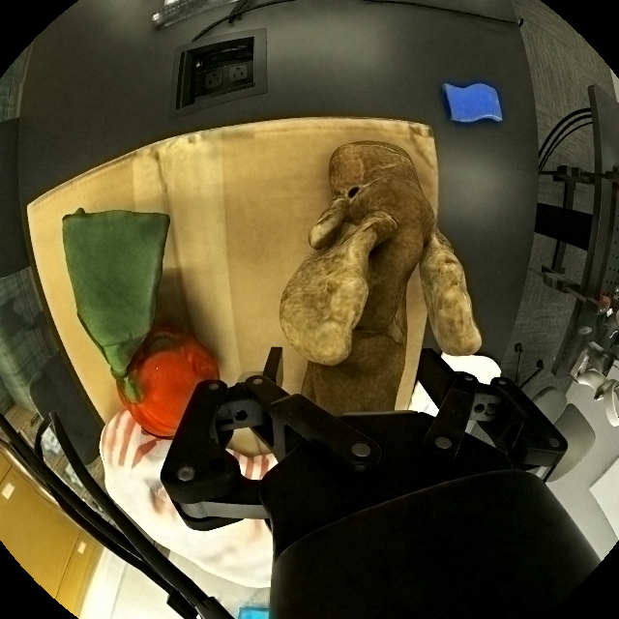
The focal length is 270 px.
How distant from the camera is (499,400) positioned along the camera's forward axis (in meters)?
0.10

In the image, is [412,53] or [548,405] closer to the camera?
[412,53]

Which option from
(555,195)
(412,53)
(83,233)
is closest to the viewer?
(83,233)

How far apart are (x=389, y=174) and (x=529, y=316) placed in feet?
5.81

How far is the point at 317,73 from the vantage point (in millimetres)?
303

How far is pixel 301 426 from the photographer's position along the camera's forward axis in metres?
0.08

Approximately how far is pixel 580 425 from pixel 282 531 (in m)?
2.03

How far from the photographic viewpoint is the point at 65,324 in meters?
0.18

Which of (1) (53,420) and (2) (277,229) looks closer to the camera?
(1) (53,420)

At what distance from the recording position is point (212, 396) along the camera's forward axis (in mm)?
97

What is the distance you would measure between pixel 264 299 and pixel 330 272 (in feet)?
0.28

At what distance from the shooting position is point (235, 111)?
0.33 metres

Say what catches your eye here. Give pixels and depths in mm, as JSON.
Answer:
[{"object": "brown toy", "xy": [391, 212], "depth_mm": 105}]

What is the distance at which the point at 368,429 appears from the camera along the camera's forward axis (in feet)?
0.28

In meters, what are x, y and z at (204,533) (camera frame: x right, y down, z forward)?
(-0.091, 0.194, 0.160)

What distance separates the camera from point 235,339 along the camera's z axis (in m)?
0.19

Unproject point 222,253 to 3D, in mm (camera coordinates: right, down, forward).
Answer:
(-56, -36, 164)
